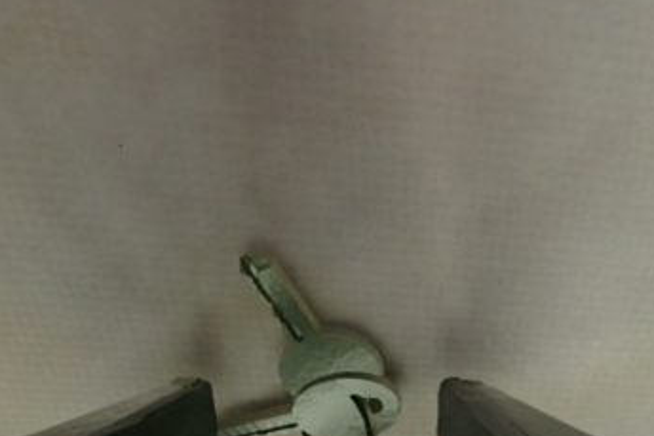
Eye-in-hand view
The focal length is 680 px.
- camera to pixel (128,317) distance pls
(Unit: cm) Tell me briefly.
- I'd say 10.1cm.
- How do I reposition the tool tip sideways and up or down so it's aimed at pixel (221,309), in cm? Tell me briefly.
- That's 1.6cm left and 0.7cm up.
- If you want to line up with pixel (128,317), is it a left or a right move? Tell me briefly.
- I'm going with left.
